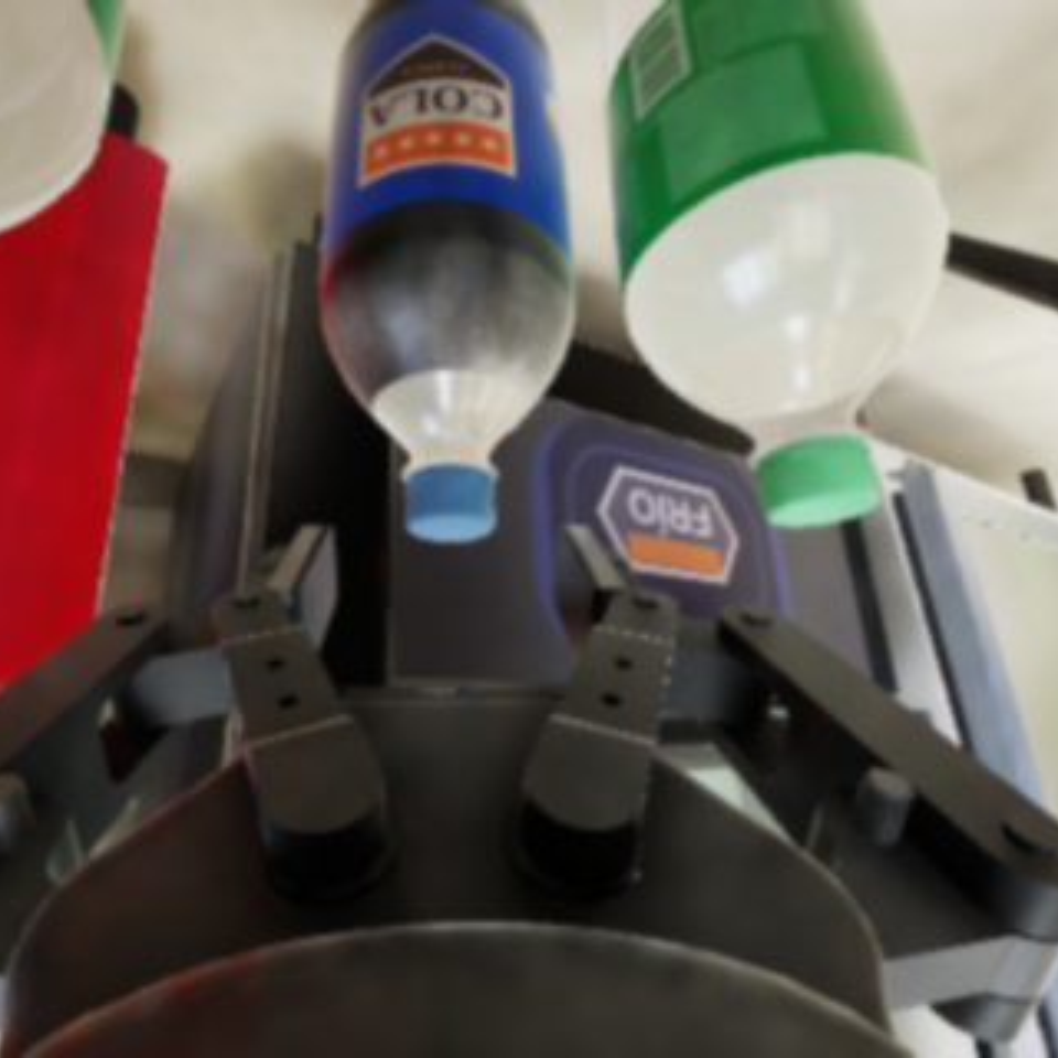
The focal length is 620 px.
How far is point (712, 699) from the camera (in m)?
0.11
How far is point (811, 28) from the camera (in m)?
0.17
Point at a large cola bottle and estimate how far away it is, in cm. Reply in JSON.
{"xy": [421, 157], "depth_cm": 19.2}
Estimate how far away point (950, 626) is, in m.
0.60
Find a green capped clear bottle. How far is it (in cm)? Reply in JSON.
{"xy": [788, 173], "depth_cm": 16.1}
